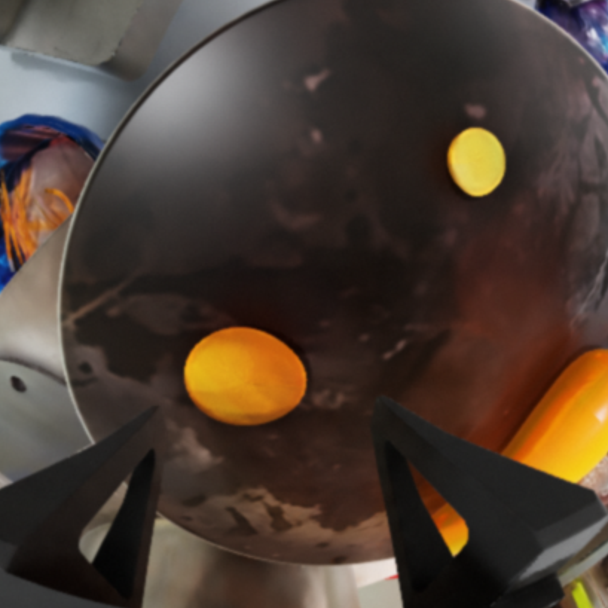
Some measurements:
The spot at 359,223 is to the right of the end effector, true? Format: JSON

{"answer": true}

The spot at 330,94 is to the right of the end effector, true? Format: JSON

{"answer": true}

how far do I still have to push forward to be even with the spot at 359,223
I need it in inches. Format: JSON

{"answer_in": 1.2}

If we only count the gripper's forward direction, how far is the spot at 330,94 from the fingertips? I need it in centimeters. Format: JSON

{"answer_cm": 3.0}

